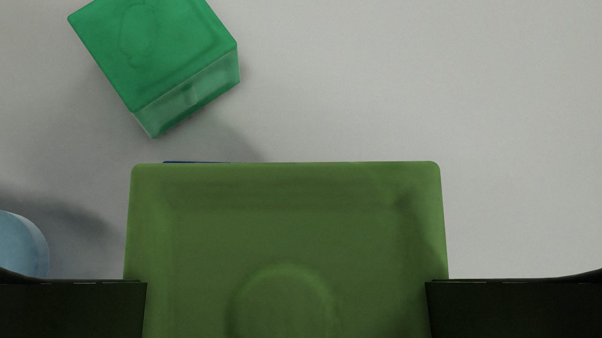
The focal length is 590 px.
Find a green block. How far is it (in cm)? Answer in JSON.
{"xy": [186, 68], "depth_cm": 24.9}
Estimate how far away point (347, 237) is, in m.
0.100
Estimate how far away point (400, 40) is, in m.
0.311
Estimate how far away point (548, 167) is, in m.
0.294
